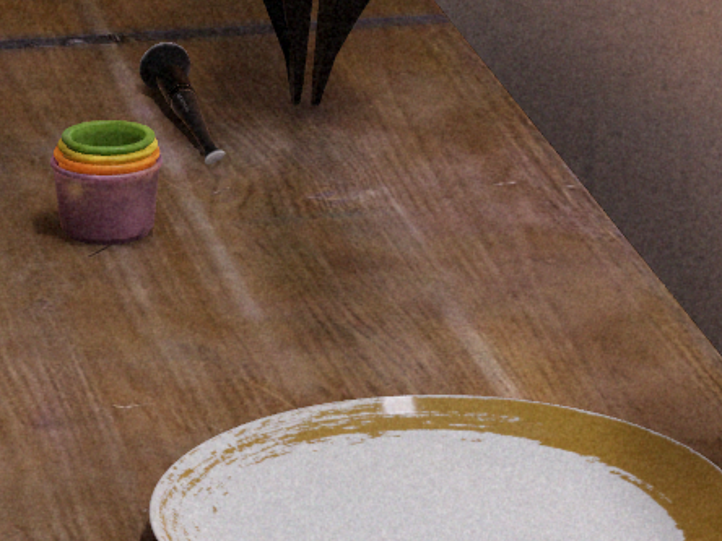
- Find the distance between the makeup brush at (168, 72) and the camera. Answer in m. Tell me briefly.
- About 2.27 metres.
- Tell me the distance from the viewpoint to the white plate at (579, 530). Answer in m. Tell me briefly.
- 1.70 metres.
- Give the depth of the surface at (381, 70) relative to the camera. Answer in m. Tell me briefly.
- Depth: 2.35 metres.
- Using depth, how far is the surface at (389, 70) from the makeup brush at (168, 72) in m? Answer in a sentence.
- That's roughly 0.15 metres.
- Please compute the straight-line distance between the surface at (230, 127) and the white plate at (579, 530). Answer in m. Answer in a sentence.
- The distance is about 0.60 metres.
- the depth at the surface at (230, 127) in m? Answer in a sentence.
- That's 2.24 metres.
